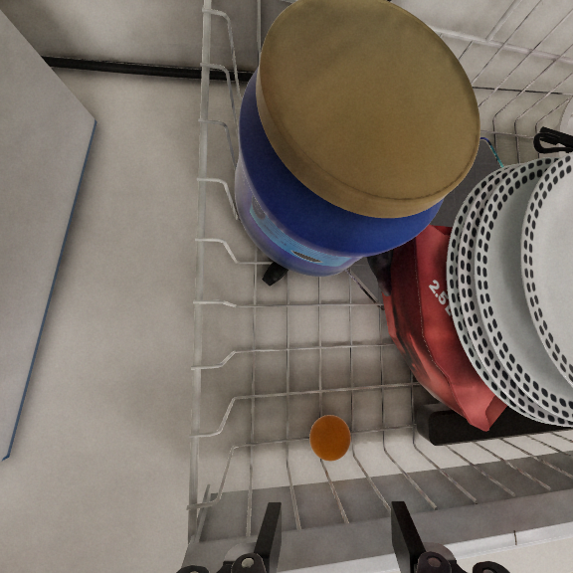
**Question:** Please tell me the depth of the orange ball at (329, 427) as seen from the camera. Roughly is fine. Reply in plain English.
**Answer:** Approximately 28 centimetres.

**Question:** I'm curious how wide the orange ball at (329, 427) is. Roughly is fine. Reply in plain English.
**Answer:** Roughly 4 centimetres.

